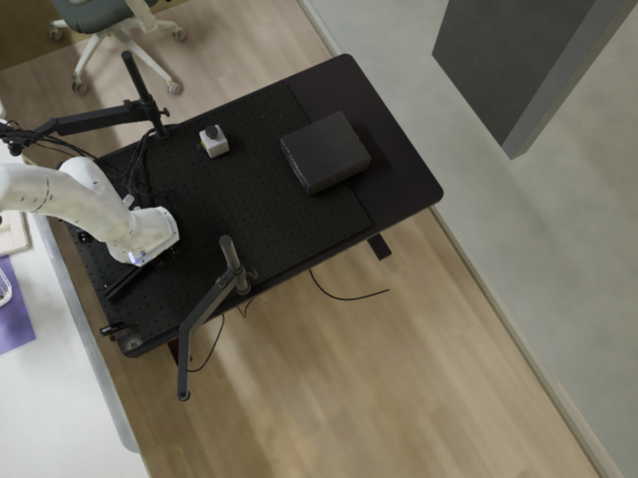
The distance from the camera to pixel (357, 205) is 1.9 meters.
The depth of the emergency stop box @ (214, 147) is 1.9 meters.
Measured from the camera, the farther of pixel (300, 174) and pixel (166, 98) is pixel (166, 98).
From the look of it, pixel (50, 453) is 1.6 meters from the camera.
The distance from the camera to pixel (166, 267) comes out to 1.8 meters.
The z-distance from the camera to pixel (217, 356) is 2.4 meters.
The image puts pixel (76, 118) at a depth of 1.7 meters.
